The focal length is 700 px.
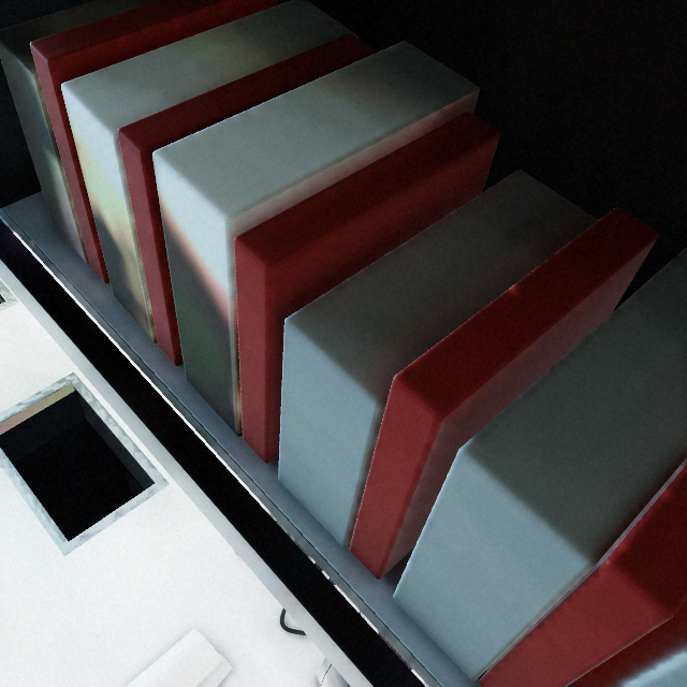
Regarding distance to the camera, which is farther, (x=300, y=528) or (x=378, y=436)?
(x=300, y=528)

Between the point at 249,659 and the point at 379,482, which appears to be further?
the point at 249,659

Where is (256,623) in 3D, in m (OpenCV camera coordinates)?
(-0.122, 0.391, 0.983)

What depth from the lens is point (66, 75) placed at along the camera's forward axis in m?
0.358

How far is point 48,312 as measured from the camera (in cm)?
45.6

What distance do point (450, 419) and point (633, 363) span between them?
7.9cm

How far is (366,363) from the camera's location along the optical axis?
0.909ft

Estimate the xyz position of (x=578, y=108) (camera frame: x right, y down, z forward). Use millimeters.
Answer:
(159, -159, 476)

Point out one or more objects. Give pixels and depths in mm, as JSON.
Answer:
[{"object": "grey-blue box", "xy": [613, 430], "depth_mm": 251}]

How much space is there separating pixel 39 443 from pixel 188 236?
107.2cm

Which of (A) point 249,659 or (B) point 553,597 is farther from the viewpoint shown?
(A) point 249,659

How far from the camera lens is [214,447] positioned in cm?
42.2

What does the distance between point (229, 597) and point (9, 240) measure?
673 mm

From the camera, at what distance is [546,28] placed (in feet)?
1.517

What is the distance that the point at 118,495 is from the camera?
1676 millimetres

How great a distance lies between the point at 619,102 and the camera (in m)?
0.451

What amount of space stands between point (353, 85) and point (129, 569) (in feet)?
2.837

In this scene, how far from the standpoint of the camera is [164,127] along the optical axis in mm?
324
